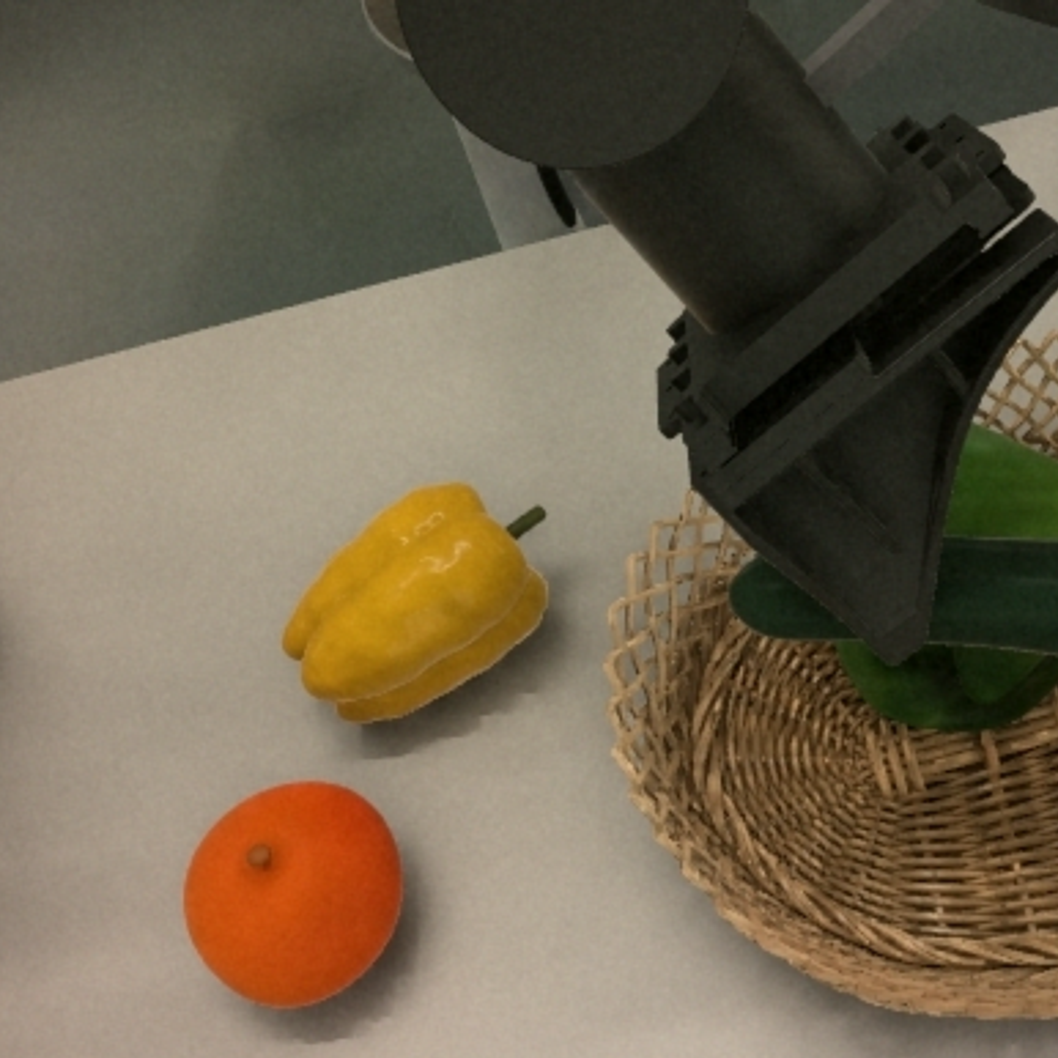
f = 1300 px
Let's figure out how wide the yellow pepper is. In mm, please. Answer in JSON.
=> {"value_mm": 69}
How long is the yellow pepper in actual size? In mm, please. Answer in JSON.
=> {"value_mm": 112}
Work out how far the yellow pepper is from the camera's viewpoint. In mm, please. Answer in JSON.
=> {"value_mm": 462}
